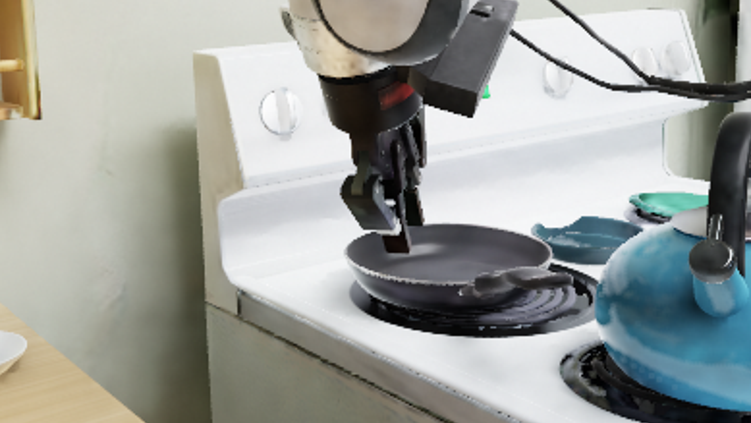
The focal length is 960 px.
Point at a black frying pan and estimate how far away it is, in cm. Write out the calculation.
Pixel: (433, 279)
Edges: (349, 266), (548, 266)
Span in pixels = 548 - 349 = 199 px
True span ~ 18.3 cm
Depth = focal length * true span / span in pixels = 960 * 18.3 / 199 = 88.3 cm
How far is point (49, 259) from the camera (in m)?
1.053
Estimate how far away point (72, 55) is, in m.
1.033
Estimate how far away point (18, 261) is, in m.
1.035
